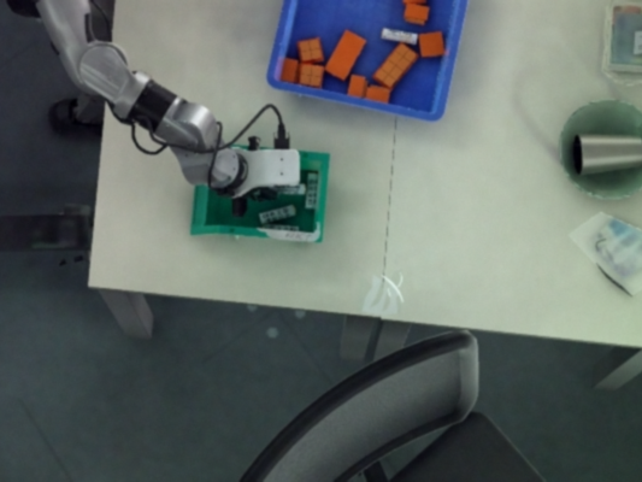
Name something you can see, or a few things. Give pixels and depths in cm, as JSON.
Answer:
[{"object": "long orange brick", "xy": [334, 68], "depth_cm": 386.4}, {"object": "silver cup", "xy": [599, 151], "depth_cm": 380.1}, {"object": "clear package", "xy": [628, 46], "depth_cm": 383.2}]

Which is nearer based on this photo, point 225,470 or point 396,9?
point 396,9

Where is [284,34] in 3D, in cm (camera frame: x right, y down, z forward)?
(-5.0, -28.4, 383.4)

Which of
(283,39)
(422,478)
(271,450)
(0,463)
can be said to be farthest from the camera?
(0,463)

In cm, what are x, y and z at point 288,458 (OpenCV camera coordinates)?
(-4.1, 27.5, 352.9)

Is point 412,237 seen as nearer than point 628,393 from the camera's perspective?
Yes

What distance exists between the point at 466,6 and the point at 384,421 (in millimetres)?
580

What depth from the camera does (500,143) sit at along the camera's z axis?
3869 mm

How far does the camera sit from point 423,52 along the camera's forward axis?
3.866m

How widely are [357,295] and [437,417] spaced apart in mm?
287

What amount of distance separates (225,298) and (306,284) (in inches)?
4.43

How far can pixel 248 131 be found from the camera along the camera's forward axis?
12.693ft

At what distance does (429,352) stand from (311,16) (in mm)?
674

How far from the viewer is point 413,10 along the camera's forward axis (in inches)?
152.46

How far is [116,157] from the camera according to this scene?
3.863 m

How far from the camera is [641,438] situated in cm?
458.7

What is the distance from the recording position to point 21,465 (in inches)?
180.05

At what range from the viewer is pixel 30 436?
4.580 meters
